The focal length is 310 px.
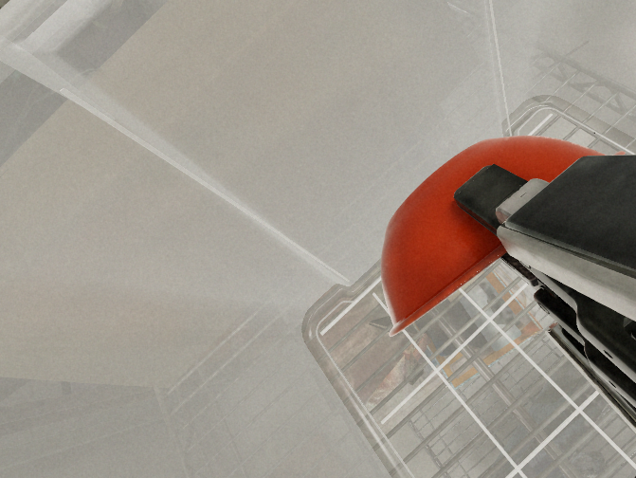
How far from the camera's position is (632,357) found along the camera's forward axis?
59 mm

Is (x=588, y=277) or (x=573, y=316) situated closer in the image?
(x=588, y=277)

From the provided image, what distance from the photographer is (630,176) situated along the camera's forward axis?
49mm

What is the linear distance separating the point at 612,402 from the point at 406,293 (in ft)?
0.280

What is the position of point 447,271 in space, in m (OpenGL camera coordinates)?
(0.055, -0.012, -0.121)

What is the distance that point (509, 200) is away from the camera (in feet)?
0.292

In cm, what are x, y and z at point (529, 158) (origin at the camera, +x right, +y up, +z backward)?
(9.2, 3.6, -11.6)

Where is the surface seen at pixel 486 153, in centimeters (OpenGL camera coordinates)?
(8.1, 4.2, -13.0)

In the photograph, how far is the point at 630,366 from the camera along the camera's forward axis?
2.33 inches

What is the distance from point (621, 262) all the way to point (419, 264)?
0.306 ft

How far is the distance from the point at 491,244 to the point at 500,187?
0.022 m

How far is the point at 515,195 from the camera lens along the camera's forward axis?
0.290ft

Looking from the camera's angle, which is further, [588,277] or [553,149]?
[553,149]

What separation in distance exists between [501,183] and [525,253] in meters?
0.052

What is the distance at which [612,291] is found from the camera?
0.042 metres

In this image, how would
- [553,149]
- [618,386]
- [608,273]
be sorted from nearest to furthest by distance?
[608,273] → [618,386] → [553,149]

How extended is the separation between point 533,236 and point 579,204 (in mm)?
11

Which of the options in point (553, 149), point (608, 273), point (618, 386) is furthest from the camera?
point (553, 149)

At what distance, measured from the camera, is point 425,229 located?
13.3 centimetres

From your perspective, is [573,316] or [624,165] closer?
[624,165]

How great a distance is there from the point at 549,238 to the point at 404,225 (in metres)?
0.093

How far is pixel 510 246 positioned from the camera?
0.235ft

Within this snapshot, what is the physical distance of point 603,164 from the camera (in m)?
0.058
